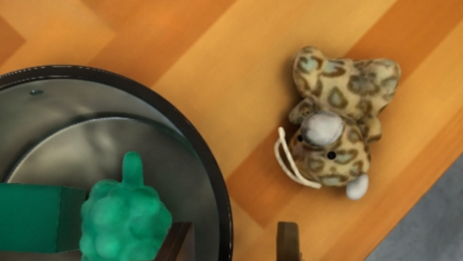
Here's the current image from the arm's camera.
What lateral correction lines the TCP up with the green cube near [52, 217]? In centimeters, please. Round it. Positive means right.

-8

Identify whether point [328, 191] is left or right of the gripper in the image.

right

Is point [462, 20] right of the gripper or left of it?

right

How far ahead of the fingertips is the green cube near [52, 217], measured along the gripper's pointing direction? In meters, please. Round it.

0.04

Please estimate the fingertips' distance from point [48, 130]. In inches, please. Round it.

5

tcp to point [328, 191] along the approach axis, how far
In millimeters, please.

78

